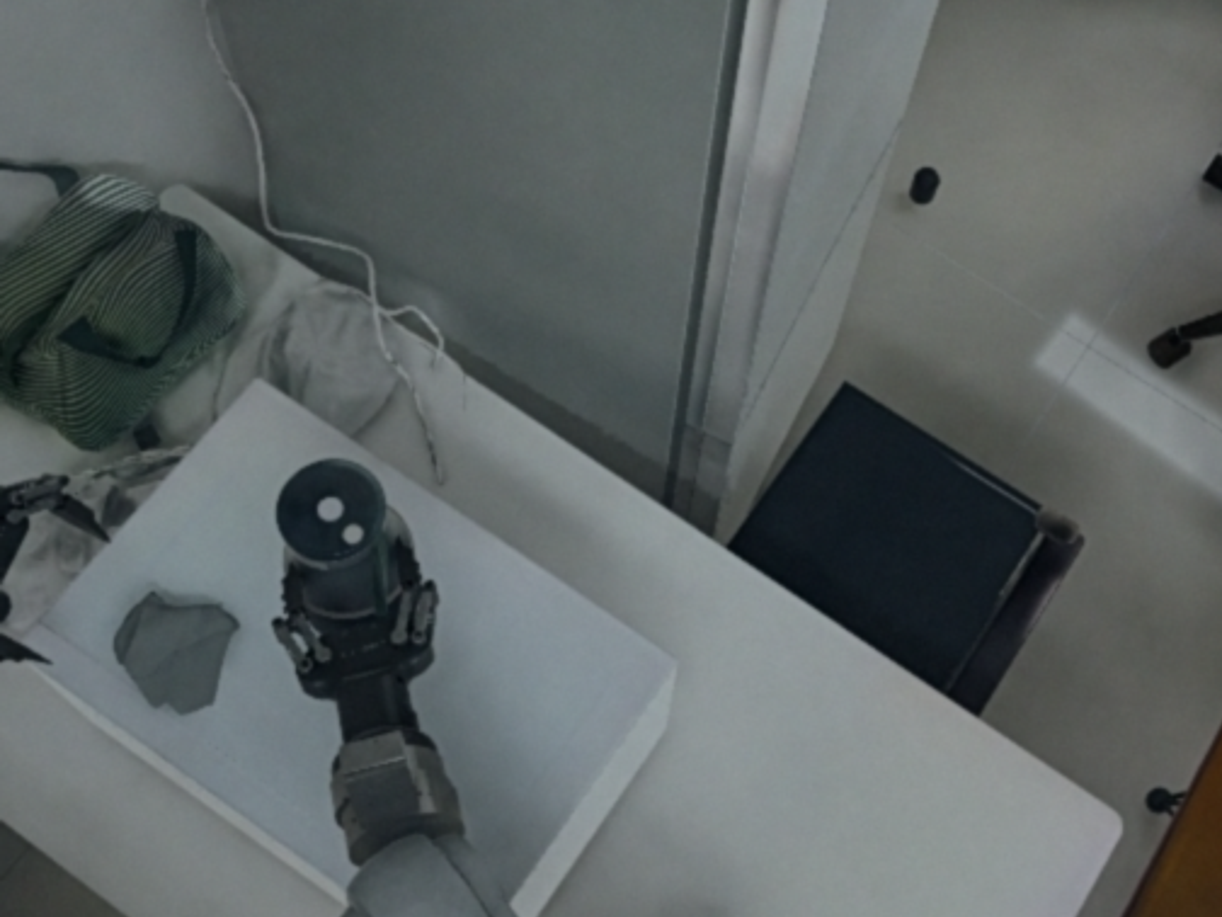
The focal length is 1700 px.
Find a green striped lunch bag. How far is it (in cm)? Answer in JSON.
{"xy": [81, 340], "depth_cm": 157.2}
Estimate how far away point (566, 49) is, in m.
1.353
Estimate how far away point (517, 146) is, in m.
1.513
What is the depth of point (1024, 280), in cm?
278.1
